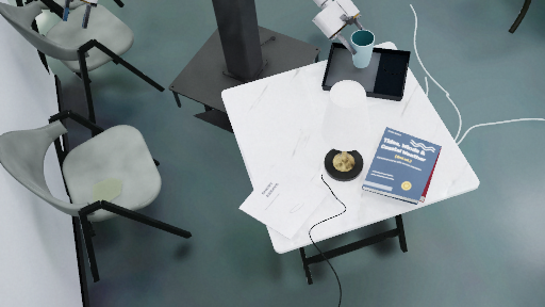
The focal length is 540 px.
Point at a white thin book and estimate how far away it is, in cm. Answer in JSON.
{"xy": [275, 209], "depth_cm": 178.2}
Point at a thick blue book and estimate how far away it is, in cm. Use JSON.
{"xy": [406, 172], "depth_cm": 173.0}
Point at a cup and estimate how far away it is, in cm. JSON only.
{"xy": [364, 41], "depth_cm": 199.2}
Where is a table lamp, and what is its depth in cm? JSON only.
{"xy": [348, 96], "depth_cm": 153.8}
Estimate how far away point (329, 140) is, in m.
1.644
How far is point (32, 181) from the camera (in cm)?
200.4
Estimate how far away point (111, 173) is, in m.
2.289
